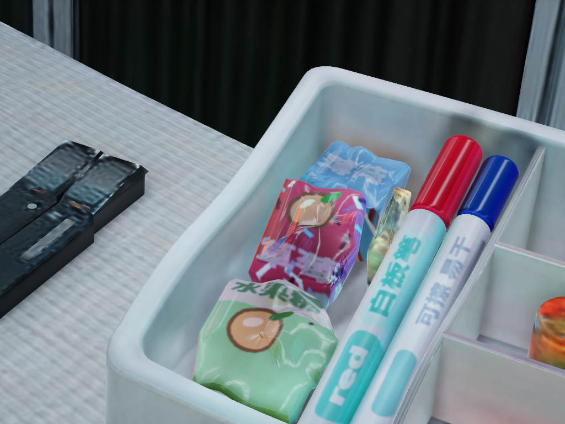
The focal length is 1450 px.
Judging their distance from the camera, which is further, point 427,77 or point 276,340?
point 427,77

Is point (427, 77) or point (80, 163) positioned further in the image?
point (427, 77)

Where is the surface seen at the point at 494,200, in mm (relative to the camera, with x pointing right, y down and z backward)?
(72, -4, -490)

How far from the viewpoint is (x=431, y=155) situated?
1.735 feet

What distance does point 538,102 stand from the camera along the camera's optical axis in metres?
1.307

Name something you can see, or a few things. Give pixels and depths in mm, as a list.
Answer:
- red candy packet (302, 227): 486 mm
- black folded laptop stand (44, 211): 841 mm

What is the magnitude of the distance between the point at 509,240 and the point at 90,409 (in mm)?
303

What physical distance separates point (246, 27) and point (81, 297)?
66.0 cm

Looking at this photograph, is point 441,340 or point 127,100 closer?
point 441,340

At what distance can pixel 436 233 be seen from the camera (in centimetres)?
48.3

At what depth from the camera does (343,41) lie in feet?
4.515

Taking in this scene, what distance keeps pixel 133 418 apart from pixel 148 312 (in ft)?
0.108

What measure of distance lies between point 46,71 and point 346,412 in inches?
24.50

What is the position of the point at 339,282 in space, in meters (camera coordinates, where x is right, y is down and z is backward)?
(0.019, 0.024, -0.483)

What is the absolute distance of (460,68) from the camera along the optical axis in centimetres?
133.7

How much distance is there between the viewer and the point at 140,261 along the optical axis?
0.831m

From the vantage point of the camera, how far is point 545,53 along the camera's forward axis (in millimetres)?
1280

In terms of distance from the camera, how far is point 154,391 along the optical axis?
43.3cm
